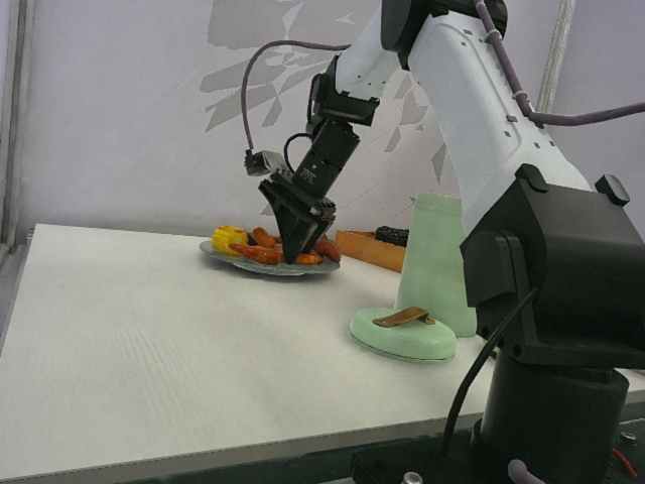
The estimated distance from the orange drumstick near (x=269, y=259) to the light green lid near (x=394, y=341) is 0.277 m.
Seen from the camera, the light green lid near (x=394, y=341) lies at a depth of 0.451 m.
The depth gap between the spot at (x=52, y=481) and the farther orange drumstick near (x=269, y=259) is 0.448 m.
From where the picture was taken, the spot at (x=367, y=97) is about 0.626 m away.
